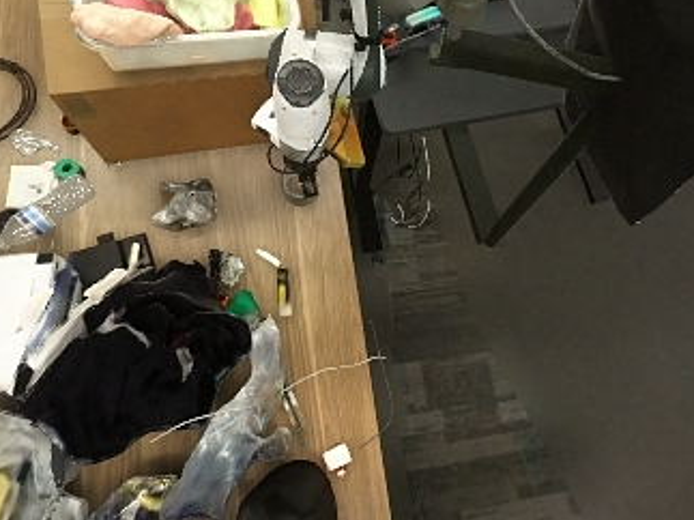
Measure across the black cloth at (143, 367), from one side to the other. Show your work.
Actual size ≈ 29.5 cm
Opposite edges: (82, 320), (210, 420)
Apparent size = √((210 − 82)² + (420 − 320)²) = 162 px
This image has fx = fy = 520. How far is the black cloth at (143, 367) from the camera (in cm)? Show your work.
Depth = focal length × actual size ÷ apparent size = 520 × 29.5 ÷ 162 = 94.7 cm
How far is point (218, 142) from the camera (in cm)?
117.3
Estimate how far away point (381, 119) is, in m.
1.04
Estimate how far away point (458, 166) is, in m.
1.05
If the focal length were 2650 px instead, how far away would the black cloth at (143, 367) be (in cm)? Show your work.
Depth = focal length × actual size ÷ apparent size = 2650 × 29.5 ÷ 162 = 482.6 cm
